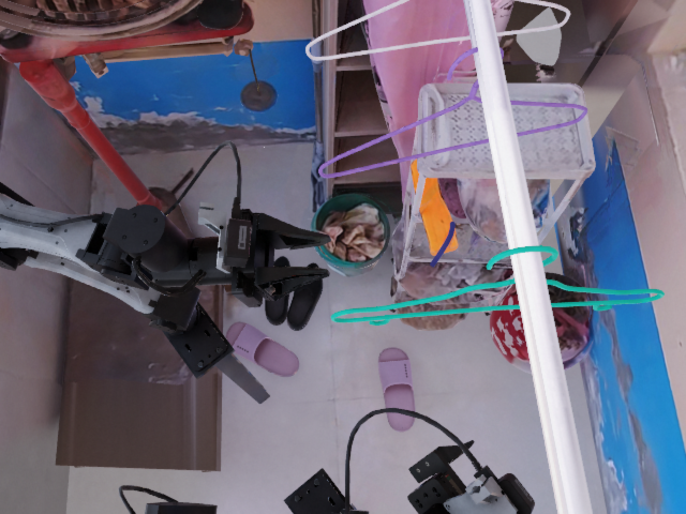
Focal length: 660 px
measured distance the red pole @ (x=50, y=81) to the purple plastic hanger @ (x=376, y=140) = 0.880 metres
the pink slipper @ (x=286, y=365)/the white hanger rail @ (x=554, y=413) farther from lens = The pink slipper
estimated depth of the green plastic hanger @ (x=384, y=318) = 0.838 metres
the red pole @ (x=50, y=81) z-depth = 1.422 metres
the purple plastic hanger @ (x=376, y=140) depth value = 0.898 metres
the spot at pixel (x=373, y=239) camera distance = 2.220 metres
